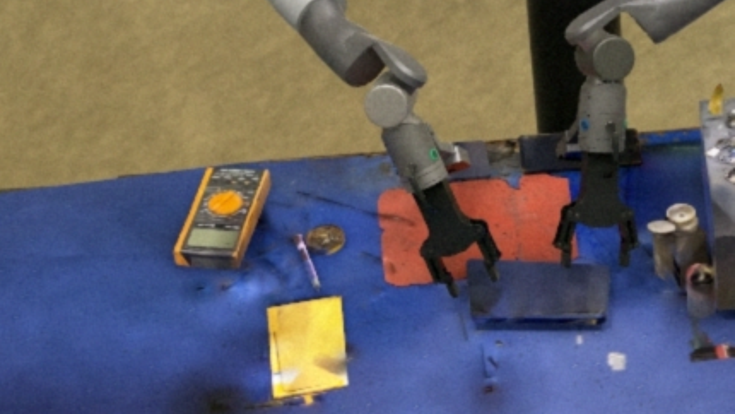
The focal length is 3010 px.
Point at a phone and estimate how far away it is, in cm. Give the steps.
Pixel: (530, 284)
Edges: (468, 290), (608, 293)
Span in pixels = √((608 - 468)² + (293 - 290)²) = 140 px
Real span ≈ 17.8 cm
Distance = focal length · real span / span in pixels = 3010 · 17.8 / 140 = 382.7 cm
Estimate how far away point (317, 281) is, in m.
3.94
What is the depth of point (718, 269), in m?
3.73
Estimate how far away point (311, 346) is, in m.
3.86
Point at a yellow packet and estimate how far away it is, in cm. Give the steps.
Pixel: (313, 324)
Edges: (270, 350), (345, 344)
Span in pixels = √((345 - 270)² + (350 - 344)²) = 75 px
Real span ≈ 9.7 cm
Distance = focal length · real span / span in pixels = 3010 · 9.7 / 75 = 389.3 cm
